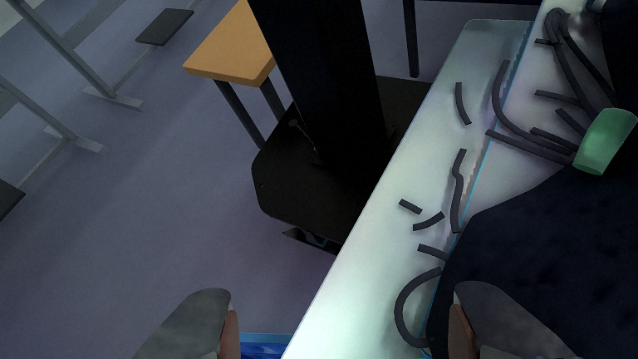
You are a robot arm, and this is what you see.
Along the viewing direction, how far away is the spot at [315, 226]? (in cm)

88.7 cm

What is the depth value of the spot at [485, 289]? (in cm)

16.5 cm

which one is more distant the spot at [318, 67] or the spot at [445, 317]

the spot at [318, 67]

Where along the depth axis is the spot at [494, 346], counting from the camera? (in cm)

12.9 cm

